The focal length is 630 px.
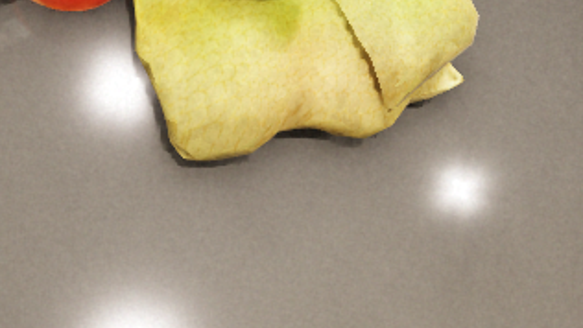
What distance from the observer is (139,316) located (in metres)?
0.27

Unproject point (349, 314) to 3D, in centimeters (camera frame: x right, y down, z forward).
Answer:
(2.7, 6.9, 29.8)

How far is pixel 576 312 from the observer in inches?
13.01

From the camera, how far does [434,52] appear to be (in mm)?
305

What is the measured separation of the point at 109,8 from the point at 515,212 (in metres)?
0.24

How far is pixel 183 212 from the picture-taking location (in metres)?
0.29

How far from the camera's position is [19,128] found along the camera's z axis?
0.28 meters

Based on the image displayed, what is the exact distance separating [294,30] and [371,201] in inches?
3.72

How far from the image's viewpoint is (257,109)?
0.905ft

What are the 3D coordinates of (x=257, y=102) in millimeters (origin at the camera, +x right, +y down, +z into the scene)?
(-15, -28, 275)

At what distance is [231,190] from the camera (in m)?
0.30

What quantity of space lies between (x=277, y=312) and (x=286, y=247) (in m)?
0.03

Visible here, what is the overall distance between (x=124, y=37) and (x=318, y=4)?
0.317 feet

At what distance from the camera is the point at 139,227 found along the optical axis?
11.11 inches

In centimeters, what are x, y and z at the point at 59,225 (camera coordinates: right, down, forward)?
(-9.9, 2.6, 27.3)

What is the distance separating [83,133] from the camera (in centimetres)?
28.7
